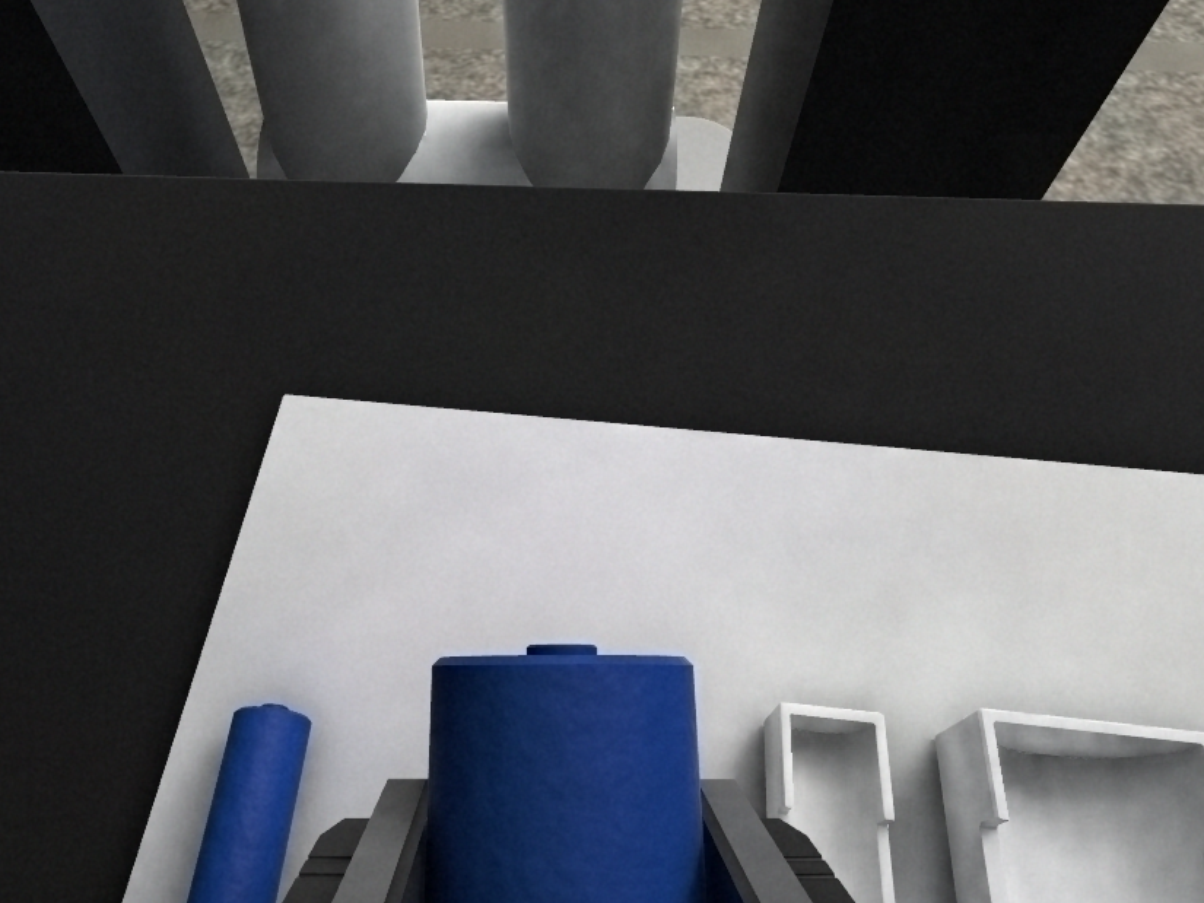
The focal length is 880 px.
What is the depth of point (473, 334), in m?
0.229
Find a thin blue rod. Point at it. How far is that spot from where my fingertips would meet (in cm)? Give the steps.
Where the fingertips would meet: at (562, 876), depth ≈ 11.2 cm
Thin blue rod: at (256, 830), depth ≈ 14.8 cm
Forward = object depth - fingertip depth = 14.8 - 11.2 = 3.6 cm
Right of the fingertips ≈ -5.0 cm
Down from the fingertips ≈ 1.3 cm
Total distance = √(forward² + right² + down²) = √(3.6² + (-5.0)² + 1.3²) = 6.3 cm
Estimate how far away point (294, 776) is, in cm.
15.6
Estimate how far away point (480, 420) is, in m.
0.207
